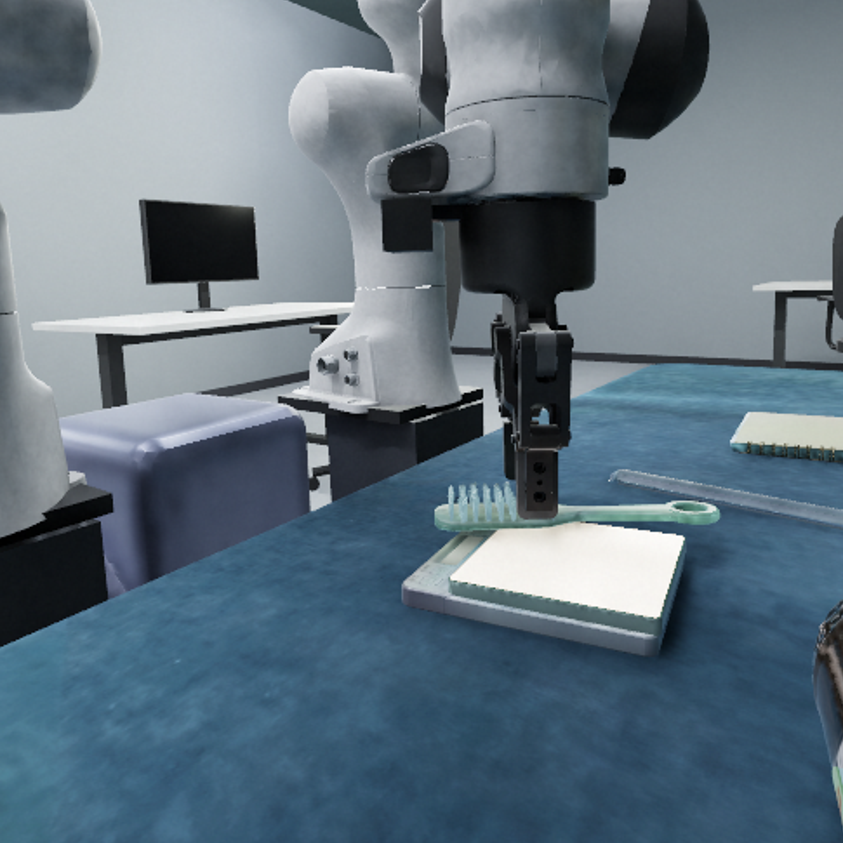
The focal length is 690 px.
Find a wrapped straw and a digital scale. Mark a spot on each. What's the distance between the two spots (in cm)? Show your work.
Wrapped straw: pixel (711, 494), depth ≈ 47.4 cm
Digital scale: pixel (487, 583), depth ≈ 33.2 cm
Offset across the image ≈ 16.7 cm
Depth offset = 47.4 - 33.2 = 14.2 cm
Total distance = sqrt(offset across the image^2 + depth offset^2) = sqrt(16.7^2 + 14.2^2) = 21.9 cm
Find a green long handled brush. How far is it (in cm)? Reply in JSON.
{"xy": [477, 520], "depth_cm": 39.7}
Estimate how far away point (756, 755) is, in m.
0.23
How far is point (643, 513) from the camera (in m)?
0.40
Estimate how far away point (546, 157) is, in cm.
33.9
